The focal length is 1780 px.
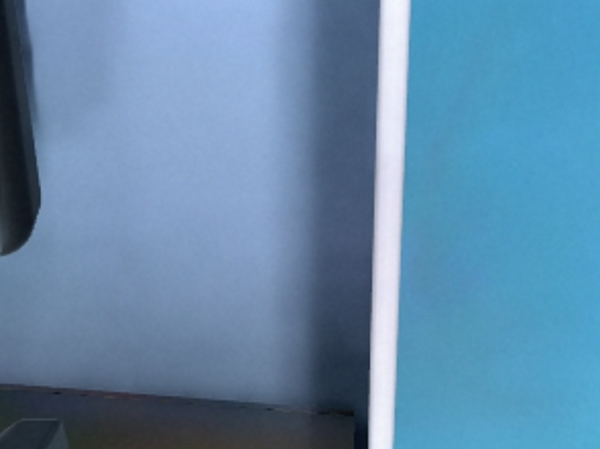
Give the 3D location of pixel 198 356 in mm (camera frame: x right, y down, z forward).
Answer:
(-72, 94, 1279)

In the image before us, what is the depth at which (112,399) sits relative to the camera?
4.242ft

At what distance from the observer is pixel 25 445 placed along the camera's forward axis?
0.107m

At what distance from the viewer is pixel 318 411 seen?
4.245ft

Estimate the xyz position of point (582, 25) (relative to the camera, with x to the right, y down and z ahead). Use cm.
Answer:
(4.7, -3.3, 29.5)

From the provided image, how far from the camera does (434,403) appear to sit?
1.119 ft

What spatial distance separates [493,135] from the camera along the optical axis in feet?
1.008

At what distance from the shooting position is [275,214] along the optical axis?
1208 mm

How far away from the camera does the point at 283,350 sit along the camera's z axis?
127.2 cm

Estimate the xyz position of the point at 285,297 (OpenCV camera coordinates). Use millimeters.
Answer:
(-10, 51, 1246)

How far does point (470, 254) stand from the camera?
322 millimetres

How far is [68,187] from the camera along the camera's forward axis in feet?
3.951
